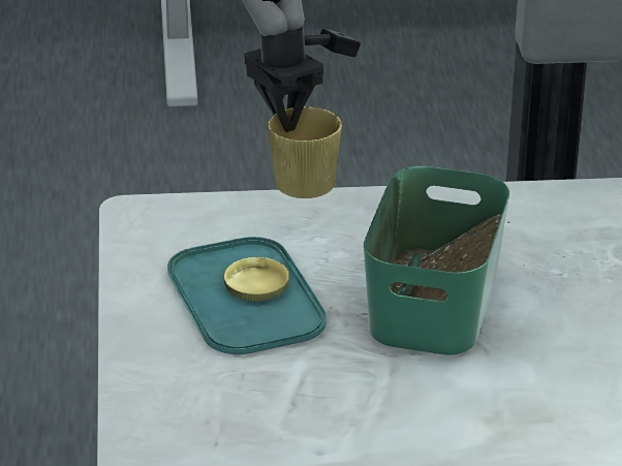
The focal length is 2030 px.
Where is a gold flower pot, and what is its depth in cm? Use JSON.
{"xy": [312, 135], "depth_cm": 272.1}
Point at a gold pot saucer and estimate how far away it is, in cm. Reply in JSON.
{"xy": [260, 286], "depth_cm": 282.7}
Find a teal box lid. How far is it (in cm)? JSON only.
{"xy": [223, 334], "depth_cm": 273.8}
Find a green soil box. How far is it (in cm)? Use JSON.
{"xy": [461, 318], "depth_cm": 267.3}
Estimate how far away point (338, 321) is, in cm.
277.4
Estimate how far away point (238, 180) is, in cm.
439.6
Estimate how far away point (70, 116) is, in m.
4.599
